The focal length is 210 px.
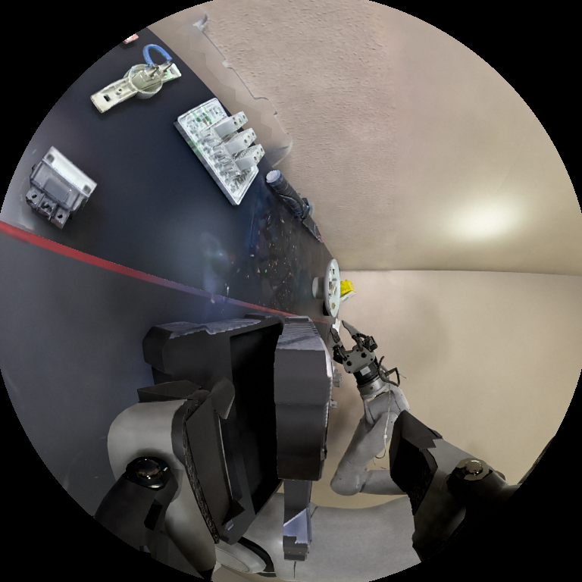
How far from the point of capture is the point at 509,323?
0.516 metres

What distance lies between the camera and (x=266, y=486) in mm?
238

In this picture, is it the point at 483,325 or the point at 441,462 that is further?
the point at 483,325

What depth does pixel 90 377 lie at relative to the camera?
0.078m

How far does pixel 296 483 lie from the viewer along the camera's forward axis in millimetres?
144

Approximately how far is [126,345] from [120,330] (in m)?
0.011

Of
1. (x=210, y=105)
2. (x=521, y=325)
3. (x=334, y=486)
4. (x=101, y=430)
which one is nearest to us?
(x=101, y=430)

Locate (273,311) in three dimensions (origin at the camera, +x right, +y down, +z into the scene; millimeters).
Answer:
(-26, 30, 305)

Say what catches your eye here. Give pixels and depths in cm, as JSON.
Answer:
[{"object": "small electrical module", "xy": [80, 190], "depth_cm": 5.9}, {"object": "white ceiling lamp holder", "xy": [318, 288], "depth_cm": 47.7}, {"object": "dark cylinder", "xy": [274, 180], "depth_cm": 26.9}]

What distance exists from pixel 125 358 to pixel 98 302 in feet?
0.139

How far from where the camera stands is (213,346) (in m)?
0.150

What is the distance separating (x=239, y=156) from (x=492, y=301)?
3.245ft

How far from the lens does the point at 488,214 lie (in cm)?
29.4

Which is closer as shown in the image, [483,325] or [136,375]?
[136,375]

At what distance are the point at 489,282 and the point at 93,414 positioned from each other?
109.8cm

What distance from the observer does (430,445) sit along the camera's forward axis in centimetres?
4.2

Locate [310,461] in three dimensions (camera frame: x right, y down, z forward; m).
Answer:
(0.011, 0.096, 0.089)

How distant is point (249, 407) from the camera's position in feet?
0.767
